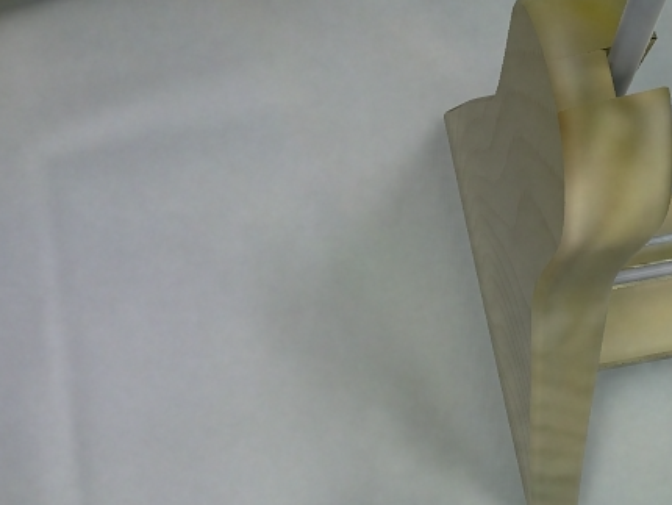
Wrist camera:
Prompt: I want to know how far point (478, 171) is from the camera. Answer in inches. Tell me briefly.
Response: Point (478, 171) appears at a camera distance of 9.3 inches.

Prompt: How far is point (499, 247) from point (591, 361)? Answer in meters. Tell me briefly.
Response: Point (499, 247) and point (591, 361) are 0.037 meters apart.

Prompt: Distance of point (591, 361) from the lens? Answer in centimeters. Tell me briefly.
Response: The depth of point (591, 361) is 19.6 centimeters.

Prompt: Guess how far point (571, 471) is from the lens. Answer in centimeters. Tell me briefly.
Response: The camera is separated from point (571, 471) by 25.7 centimeters.

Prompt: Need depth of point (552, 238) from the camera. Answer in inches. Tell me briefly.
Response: Point (552, 238) sits 5.3 inches from the camera.

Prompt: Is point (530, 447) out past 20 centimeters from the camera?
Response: Yes

